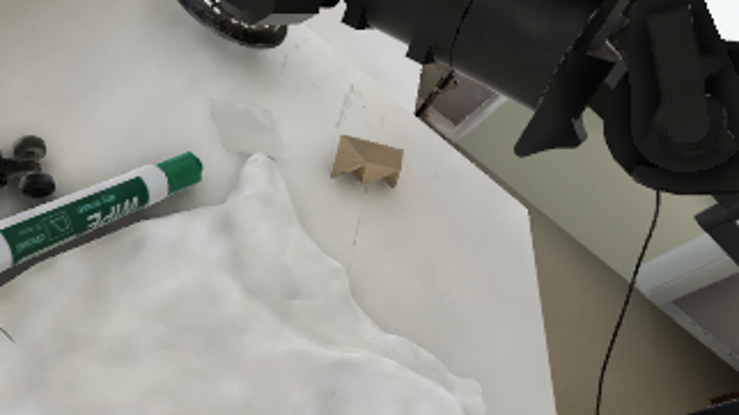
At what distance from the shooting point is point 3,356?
0.148 m

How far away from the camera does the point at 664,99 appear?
0.641 ft

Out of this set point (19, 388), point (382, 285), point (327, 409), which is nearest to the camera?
point (19, 388)

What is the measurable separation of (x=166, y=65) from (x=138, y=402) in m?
0.201

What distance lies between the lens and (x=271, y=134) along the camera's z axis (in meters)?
0.326

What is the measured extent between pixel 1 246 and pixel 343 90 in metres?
0.300

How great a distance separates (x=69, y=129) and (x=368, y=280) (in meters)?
0.181

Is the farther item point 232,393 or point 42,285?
point 232,393

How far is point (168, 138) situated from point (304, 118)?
11.7cm

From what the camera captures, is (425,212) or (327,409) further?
(425,212)

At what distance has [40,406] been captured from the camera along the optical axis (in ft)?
0.513

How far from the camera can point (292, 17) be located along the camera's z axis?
23.1cm

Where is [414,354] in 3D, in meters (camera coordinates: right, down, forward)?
(0.021, 0.075, 0.270)

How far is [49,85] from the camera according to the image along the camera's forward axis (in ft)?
0.768

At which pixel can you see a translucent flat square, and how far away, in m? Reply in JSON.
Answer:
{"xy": [251, 122], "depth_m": 0.318}

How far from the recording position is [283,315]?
9.50 inches

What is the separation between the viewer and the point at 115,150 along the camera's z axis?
9.46 inches

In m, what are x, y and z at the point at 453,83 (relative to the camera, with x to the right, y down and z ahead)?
(0.200, -0.308, 1.326)

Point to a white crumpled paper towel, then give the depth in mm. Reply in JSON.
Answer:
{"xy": [196, 358], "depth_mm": 199}
